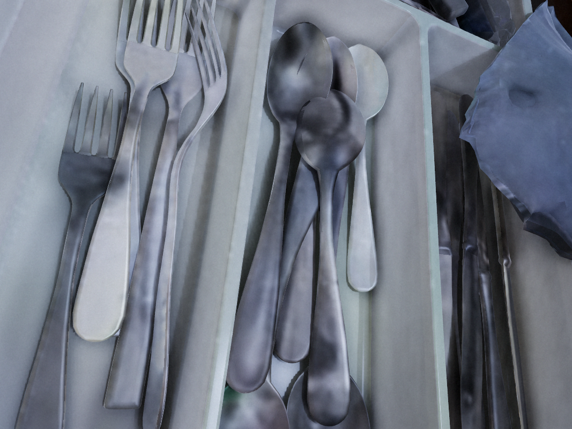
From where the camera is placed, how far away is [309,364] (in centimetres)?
17.4

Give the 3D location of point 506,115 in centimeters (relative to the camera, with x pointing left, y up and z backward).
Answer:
(-11.4, 5.1, -19.6)

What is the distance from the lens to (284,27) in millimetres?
236

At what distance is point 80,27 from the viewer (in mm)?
191

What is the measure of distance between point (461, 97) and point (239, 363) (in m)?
0.222

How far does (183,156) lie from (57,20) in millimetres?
81

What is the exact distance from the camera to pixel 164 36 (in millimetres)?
199

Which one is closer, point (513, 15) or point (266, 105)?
point (266, 105)

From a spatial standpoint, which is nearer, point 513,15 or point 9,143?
point 9,143

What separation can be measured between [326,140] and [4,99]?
0.443 ft

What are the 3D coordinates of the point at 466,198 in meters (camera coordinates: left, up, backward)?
(-0.110, 0.010, -0.232)

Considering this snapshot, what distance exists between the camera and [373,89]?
0.237m

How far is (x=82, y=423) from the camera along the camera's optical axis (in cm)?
14.4

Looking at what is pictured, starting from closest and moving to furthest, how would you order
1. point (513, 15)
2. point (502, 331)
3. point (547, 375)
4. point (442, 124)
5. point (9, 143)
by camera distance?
point (9, 143), point (547, 375), point (502, 331), point (442, 124), point (513, 15)

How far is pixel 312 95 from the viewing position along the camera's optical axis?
219mm

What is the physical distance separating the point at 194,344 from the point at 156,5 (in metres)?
0.168

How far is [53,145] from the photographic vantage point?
171mm
